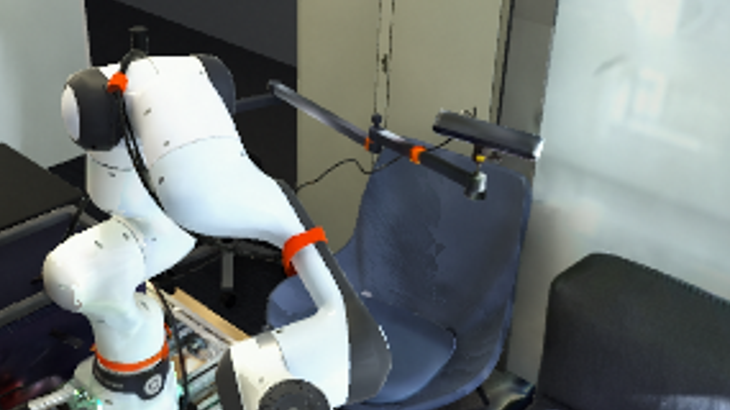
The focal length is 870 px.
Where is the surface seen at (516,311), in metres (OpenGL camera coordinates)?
(0.502, -0.353, -2.965)

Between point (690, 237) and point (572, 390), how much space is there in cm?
54.3

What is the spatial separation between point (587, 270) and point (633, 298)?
0.495 ft

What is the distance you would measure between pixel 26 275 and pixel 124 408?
351mm

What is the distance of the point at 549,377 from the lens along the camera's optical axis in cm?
239.5

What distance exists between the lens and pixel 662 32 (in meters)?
2.283

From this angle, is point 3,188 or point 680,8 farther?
point 680,8

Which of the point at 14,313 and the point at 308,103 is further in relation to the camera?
the point at 308,103

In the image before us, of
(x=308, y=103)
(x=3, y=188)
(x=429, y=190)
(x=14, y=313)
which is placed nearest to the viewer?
(x=14, y=313)

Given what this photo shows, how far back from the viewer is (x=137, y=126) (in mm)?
991

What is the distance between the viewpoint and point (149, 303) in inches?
53.99

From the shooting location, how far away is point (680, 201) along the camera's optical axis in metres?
2.433

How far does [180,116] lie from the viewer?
3.082 ft

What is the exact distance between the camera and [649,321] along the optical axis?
7.008 feet

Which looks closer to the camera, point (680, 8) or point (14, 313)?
point (14, 313)

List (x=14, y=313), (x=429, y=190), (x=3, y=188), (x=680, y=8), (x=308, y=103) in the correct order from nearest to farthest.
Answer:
(x=14, y=313) → (x=308, y=103) → (x=3, y=188) → (x=680, y=8) → (x=429, y=190)

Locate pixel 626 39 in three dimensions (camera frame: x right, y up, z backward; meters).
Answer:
(0.701, 0.446, -2.354)

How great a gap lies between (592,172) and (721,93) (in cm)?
44.8

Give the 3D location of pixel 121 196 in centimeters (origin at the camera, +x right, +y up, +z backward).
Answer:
(-33.8, 1.2, -118.7)

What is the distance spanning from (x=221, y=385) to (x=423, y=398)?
156.6 centimetres

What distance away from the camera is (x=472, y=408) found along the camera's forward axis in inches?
115.12

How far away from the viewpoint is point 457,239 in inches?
108.17

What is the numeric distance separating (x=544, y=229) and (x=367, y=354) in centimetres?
195.4
